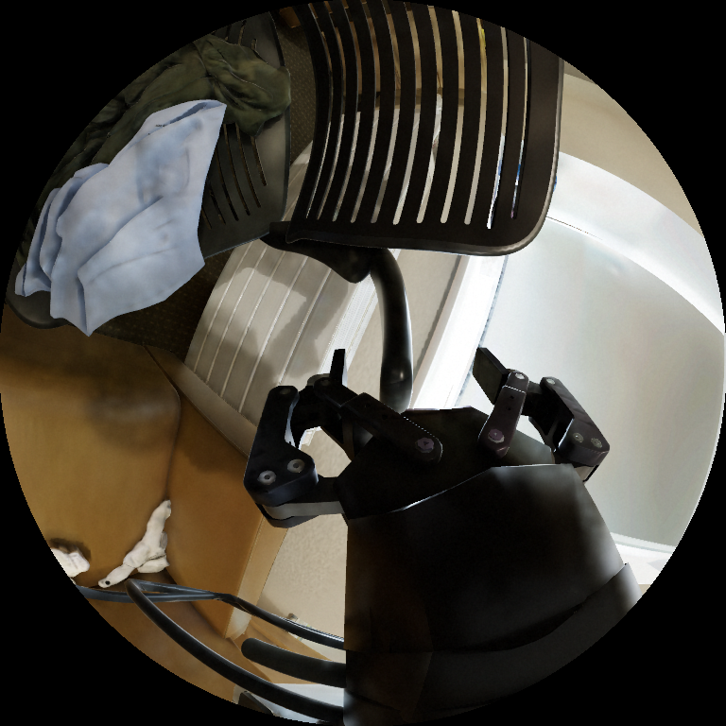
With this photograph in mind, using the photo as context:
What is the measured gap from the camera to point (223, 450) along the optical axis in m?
0.327

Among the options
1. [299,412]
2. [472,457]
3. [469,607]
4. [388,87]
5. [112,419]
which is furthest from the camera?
[112,419]

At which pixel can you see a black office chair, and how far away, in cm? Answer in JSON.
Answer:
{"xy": [353, 250], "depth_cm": 29.1}

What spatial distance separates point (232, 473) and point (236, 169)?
1.561ft

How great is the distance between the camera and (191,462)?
1.136 ft

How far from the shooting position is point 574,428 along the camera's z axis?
7.6 cm

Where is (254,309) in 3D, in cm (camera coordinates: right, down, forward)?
(-24.8, -12.2, 53.0)

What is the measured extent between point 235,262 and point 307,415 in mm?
655

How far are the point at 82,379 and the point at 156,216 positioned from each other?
0.280 m

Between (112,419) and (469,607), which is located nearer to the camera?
(469,607)

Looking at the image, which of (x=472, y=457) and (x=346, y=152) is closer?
(x=472, y=457)

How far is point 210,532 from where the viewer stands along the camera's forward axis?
1.016ft

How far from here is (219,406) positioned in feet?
1.418

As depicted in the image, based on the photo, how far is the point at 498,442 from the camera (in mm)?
71

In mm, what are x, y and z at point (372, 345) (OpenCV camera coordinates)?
(22, -39, 562)

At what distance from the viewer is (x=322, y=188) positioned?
0.907ft

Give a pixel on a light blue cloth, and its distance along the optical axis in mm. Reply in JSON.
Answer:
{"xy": [133, 254], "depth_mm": 146}

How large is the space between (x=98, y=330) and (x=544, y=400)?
90.7 cm

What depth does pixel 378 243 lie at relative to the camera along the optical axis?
262mm
